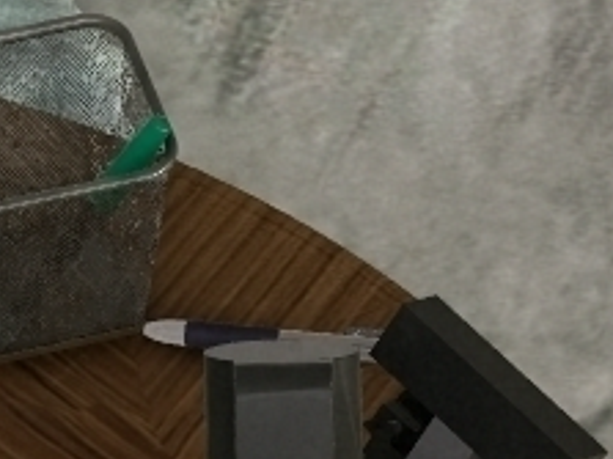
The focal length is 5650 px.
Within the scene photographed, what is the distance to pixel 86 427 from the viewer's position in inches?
91.02

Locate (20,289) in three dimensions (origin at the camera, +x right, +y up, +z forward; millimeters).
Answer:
(-116, -25, 2294)

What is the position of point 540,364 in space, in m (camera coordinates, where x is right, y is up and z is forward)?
(0.123, -0.071, 2.981)

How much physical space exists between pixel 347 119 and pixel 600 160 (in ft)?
0.465

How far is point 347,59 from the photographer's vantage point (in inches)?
124.26

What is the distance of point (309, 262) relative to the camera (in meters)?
2.374

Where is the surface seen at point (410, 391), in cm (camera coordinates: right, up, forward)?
(3.9, -6.0, 208.2)

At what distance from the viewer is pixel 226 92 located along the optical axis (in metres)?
3.133

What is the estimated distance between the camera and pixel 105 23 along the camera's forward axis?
2314mm

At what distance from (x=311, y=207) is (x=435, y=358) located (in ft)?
3.269

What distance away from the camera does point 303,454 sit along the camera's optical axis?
79.29 inches

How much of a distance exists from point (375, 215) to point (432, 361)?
3.256ft

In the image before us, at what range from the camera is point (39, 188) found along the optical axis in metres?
2.369

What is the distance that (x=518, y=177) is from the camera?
308.9cm

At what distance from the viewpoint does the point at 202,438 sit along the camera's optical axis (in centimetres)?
230.8
